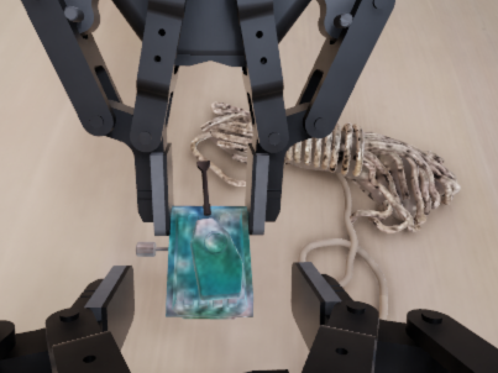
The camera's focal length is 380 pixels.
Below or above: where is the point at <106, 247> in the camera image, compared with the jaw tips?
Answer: above
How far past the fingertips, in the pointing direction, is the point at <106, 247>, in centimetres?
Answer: about 12.9 centimetres
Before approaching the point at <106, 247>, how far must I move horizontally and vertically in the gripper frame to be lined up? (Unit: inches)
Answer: left by 3.0 inches, down by 1.0 inches
